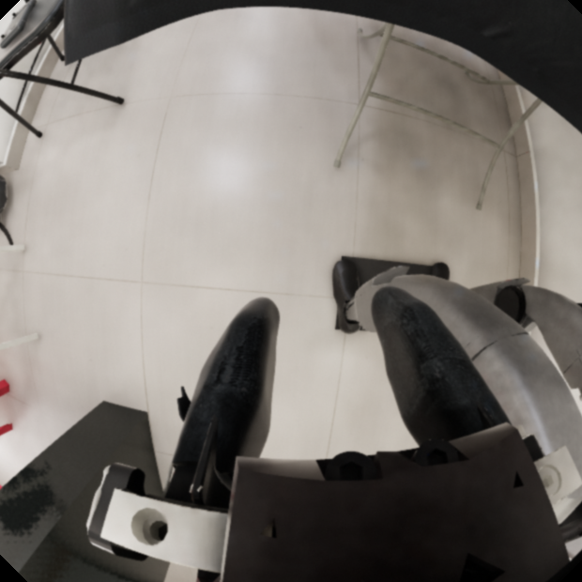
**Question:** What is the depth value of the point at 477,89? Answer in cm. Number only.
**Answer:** 69.3

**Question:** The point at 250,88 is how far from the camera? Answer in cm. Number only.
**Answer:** 67.9

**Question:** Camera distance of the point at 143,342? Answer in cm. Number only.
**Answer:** 74.3

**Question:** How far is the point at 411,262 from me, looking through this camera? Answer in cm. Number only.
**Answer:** 74.9

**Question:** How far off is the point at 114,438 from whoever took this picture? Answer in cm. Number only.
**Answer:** 58.3

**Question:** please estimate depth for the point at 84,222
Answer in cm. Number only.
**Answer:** 69.8

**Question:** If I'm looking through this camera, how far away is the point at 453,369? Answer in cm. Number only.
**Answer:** 5.4

